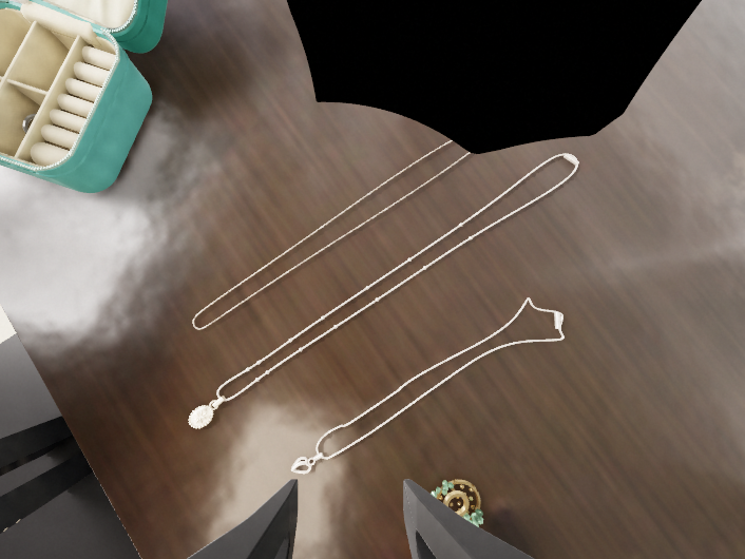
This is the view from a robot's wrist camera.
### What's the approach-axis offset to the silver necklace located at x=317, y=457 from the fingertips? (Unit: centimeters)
Around 5.9cm to go.

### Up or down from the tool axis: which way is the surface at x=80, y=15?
For pointing at the surface at x=80, y=15, the required vertical shift in the tool frame is up.

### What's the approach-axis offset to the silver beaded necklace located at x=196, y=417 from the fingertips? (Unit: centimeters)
Around 5.9cm to go.

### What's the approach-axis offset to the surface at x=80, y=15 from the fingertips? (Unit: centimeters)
Around 4.7cm to go.

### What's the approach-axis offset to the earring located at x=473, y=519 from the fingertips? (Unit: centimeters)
Around 5.3cm to go.

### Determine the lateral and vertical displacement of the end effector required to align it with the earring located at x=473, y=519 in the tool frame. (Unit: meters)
Move the gripper 0.074m to the right and 0.055m down.

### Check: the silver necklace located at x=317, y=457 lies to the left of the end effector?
Yes

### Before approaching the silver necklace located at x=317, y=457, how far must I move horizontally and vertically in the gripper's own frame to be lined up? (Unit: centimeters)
In the end effector's frame, pointing the fingers straight at the silver necklace located at x=317, y=457 calls for a shift of 1.8cm to the left and 2.3cm down.

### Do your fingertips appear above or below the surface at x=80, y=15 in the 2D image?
In the 2D image, the fingertips are below the surface at x=80, y=15.

